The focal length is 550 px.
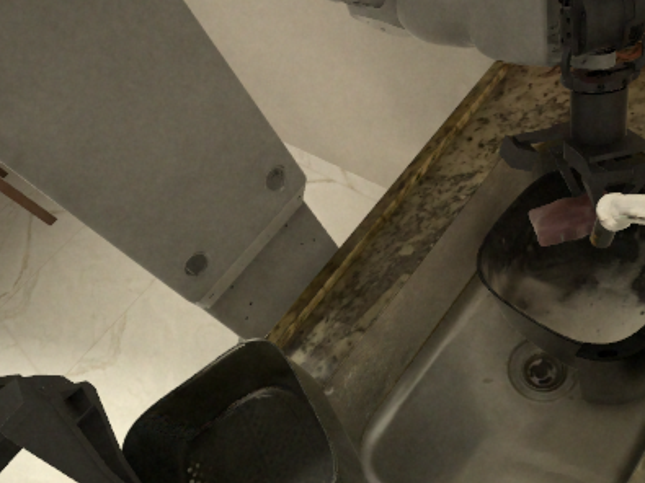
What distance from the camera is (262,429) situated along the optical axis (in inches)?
25.63

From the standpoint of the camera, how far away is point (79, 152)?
45.1cm

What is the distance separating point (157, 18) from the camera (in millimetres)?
447

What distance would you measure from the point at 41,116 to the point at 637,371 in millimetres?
609

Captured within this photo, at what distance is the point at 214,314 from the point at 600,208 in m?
0.49

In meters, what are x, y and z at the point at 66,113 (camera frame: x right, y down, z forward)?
(-0.187, -0.095, 0.433)

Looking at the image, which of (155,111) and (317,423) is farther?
(317,423)

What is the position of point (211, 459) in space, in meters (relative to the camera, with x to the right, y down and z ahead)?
(-0.125, 0.251, 0.658)

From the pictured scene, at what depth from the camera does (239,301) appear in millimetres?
714

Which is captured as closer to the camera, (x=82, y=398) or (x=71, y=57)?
(x=82, y=398)

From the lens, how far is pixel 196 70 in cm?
48.5

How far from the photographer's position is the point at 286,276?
0.75 meters

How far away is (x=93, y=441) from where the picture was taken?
0.956 feet

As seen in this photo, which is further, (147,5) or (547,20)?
(547,20)

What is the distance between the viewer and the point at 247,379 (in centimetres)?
65.7

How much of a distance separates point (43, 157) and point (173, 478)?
0.39 m

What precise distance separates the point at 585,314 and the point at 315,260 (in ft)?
1.24
